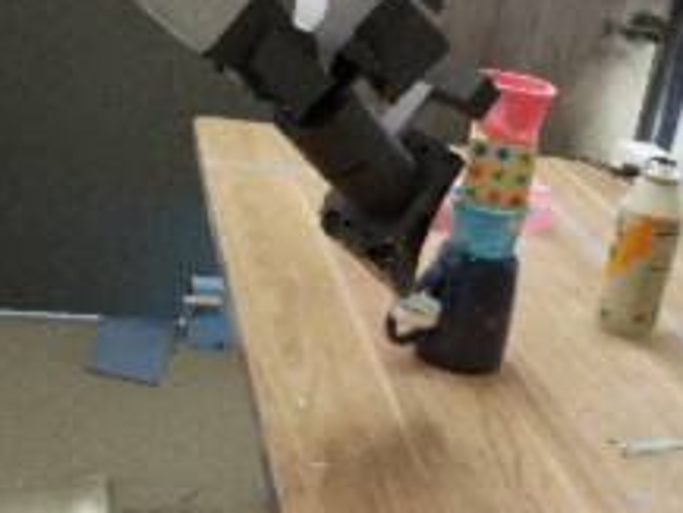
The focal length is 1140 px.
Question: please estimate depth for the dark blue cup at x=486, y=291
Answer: 96.1 centimetres

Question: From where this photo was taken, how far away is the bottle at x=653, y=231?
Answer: 107.5 centimetres

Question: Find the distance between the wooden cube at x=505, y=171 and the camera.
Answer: 93.2 centimetres

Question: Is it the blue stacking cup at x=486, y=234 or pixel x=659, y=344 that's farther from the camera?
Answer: pixel x=659, y=344

